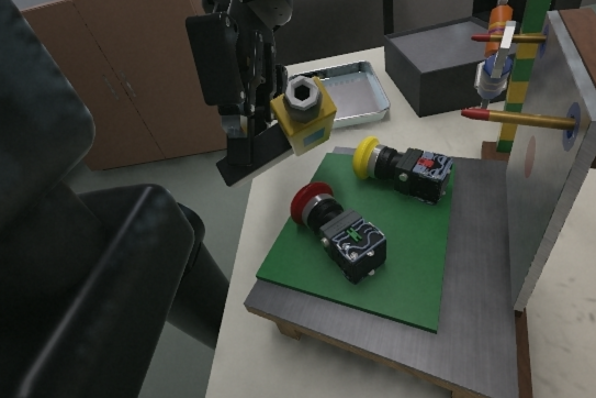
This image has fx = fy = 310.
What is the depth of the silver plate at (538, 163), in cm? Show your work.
True span ≈ 12.6 cm
Opposite edges: (516, 309), (580, 59)
Span in the image = sqrt((580 - 516)^2 + (309 - 59)^2) = 258 px
Depth = focal length * true span / span in the image = 310 * 12.6 / 258 = 15.1 cm
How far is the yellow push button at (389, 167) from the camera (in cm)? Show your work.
True span ≈ 7.9 cm
Opposite edges: (353, 158), (447, 182)
Span in the image = sqrt((447 - 353)^2 + (182 - 158)^2) = 97 px
Depth = focal length * true span / span in the image = 310 * 7.9 / 97 = 25.2 cm
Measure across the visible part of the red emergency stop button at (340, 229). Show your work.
True span ≈ 8.0 cm
Opposite edges: (302, 188), (377, 269)
Span in the image = sqrt((377 - 302)^2 + (269 - 188)^2) = 110 px
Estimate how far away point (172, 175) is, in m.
1.849
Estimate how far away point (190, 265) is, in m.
0.460
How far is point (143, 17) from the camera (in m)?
1.425
